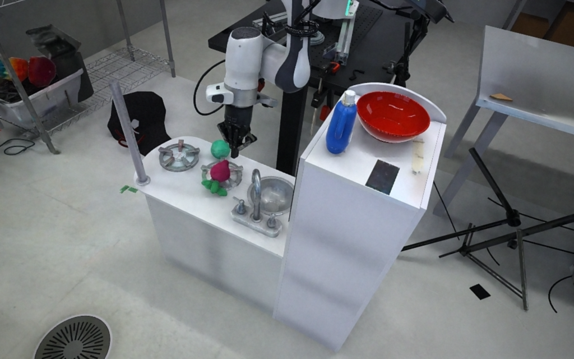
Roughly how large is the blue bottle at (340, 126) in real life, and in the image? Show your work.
True size: about 10.3 cm
Opposite edges: (334, 154), (346, 106)
Apparent size = sqrt((346 - 334)^2 + (154 - 106)^2) = 49 px
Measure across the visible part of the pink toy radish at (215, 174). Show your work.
True size: about 9.7 cm
Opposite edges: (213, 193), (218, 162)
Apparent size = sqrt((218 - 213)^2 + (193 - 162)^2) = 31 px
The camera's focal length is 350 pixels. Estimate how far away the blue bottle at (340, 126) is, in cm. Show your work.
Depth = focal length * true size / apparent size = 350 * 10.3 / 49 = 73.6 cm
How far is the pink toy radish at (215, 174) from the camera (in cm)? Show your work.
Depth = focal length * true size / apparent size = 350 * 9.7 / 31 = 109.5 cm
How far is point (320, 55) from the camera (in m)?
1.138
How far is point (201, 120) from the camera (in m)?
2.054
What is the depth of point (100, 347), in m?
1.167
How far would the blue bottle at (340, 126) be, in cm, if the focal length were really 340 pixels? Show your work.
Depth = focal length * true size / apparent size = 340 * 10.3 / 49 = 71.5 cm
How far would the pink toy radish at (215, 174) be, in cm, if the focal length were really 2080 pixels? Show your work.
Depth = focal length * true size / apparent size = 2080 * 9.7 / 31 = 650.8 cm
